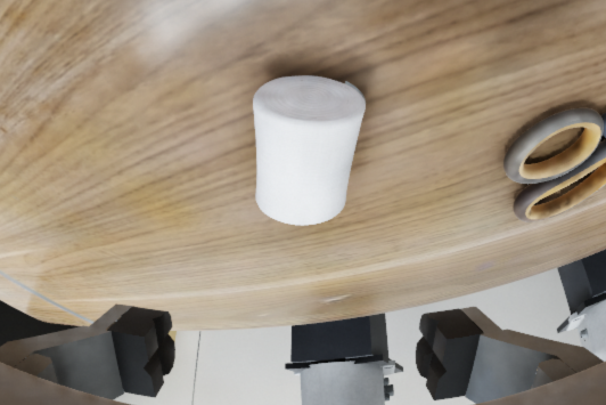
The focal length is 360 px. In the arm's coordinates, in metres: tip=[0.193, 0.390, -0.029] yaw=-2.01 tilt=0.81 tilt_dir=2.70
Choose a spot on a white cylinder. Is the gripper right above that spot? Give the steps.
White cylinder: at (318, 126)
Spot straight below the gripper: (297, 184)
Error right in the picture ≈ 0.006 m
Error up in the picture ≈ 0.026 m
Picture right, in the arm's axes = (cos(yaw), sin(yaw)) = (cos(-2.01), sin(-2.01)) = (-0.425, -0.905)
Picture up, in the arm's axes = (-sin(yaw), cos(yaw)) = (0.905, -0.425)
Move = error right × picture right + error up × picture up = 0.006 × (-0.425, -0.905) + 0.026 × (0.905, -0.425) = (0.021, -0.016) m
Goal = tip + move = (0.193, 0.390) + (0.021, -0.016) = (0.214, 0.374) m
Length of the move = √(0.021² + (-0.016)²) = 0.026 m
Lined up (within 0.02 m)? 0.026 ≥ 0.02, so no
